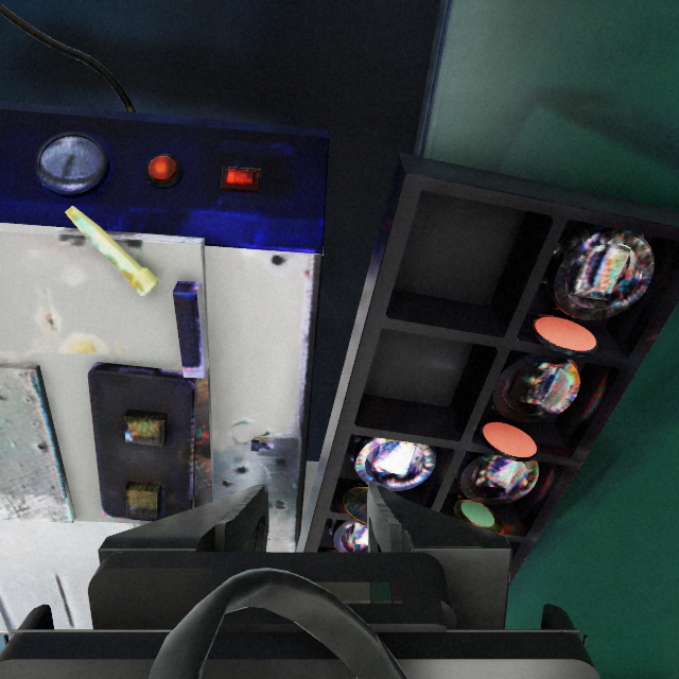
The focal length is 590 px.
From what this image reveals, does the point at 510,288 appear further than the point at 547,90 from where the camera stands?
Yes

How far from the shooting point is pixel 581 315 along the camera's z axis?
11.36 inches

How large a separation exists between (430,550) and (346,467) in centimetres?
24.8

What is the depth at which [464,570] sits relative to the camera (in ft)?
0.399

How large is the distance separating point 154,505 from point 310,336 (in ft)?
0.513

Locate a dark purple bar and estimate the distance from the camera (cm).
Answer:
(195,358), 33.6 cm

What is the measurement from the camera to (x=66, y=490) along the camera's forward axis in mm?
408

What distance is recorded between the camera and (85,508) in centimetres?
42.5

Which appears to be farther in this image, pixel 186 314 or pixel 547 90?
pixel 186 314

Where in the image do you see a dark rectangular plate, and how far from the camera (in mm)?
(138, 484), 395 mm

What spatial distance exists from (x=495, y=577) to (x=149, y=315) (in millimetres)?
264

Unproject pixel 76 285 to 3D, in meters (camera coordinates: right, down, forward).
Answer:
(-0.145, -0.030, 0.324)

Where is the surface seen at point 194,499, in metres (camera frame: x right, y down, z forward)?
(-0.104, 0.115, 0.422)

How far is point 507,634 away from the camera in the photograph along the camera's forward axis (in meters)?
0.100

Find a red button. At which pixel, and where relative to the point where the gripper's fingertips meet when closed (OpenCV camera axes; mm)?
(167, 167), offset (-99, -161, 162)

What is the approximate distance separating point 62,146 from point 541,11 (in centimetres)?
28.1

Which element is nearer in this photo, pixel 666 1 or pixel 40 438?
pixel 666 1

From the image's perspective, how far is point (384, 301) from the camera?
10.65 inches

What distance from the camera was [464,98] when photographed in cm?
25.0

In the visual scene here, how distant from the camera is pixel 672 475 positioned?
377 millimetres
